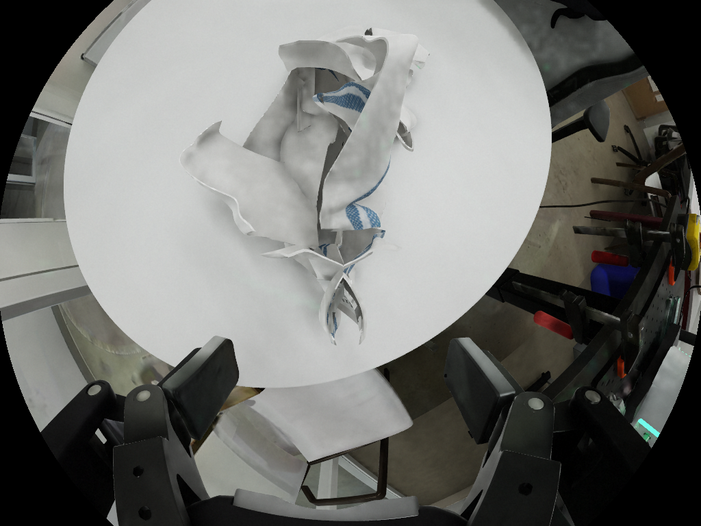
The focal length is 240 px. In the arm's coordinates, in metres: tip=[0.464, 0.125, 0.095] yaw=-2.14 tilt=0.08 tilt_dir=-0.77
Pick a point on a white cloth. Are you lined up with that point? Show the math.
White cloth: at (285, 158)
Spot straight below the gripper: (343, 298)
Gap right in the image: about -0.054 m
Gap up in the image: about 0.119 m
Image right, in the arm's axes = (cos(yaw), sin(yaw)) = (cos(-2.14), sin(-2.14)) = (-0.539, -0.842)
Image up, in the arm's axes = (-sin(yaw), cos(yaw)) = (0.842, -0.539)
Move = gap right * image right + gap up * image up = -0.054 * (-0.539, -0.842) + 0.119 * (0.842, -0.539) = (0.129, -0.019) m
New position = tip + move = (0.464, 0.125) + (0.129, -0.019) = (0.593, 0.106) m
Distance to move = sqrt(0.129^2 + (-0.019)^2) = 0.130 m
Lined up (within 0.02 m)? 0.130 >= 0.02, so no
